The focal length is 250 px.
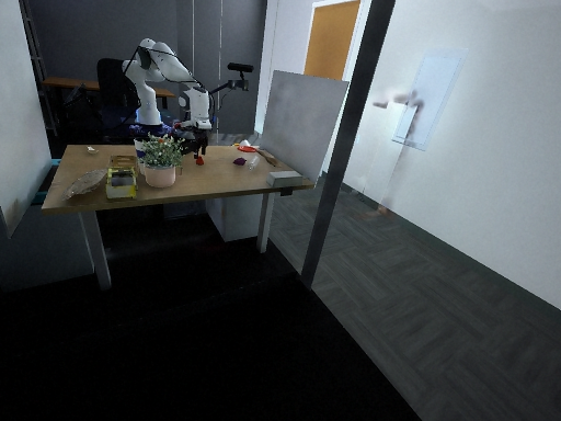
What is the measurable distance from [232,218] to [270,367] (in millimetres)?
1029

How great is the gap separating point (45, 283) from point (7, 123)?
3.066 feet

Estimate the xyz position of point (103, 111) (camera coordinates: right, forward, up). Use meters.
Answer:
(-1.558, 2.191, 0.873)

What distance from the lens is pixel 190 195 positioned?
1076 millimetres

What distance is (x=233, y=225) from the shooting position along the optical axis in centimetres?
192.9

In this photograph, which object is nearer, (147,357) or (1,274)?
(147,357)

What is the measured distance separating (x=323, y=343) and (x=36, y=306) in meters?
1.526

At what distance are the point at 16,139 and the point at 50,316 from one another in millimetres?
878

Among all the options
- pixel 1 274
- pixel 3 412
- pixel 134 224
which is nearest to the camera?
pixel 3 412

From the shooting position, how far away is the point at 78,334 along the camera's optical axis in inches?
47.40

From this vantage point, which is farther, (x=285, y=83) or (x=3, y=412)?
(x=285, y=83)

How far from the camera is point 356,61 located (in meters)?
1.134

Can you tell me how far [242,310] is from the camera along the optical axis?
146.9 centimetres

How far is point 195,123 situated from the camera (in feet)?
4.116

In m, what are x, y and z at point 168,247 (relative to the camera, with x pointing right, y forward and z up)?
(-0.837, 1.854, -0.273)

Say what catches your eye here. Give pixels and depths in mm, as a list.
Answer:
- yellow boxy container (117, 185): 909 mm
- crumpled plastic bag (90, 179): 915 mm
- white rectangular block (283, 180): 1283 mm
- green potted plant (158, 152): 1041 mm

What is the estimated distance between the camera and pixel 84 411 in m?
0.959

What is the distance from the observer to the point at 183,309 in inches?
52.42
